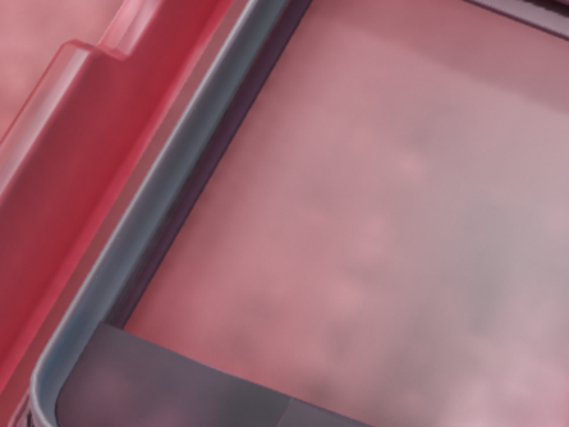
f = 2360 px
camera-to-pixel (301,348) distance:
36.1 centimeters
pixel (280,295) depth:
36.6 centimeters
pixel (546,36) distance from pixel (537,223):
3.8 centimeters
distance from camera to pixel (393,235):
37.4 centimeters
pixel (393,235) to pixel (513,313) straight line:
2.3 centimeters
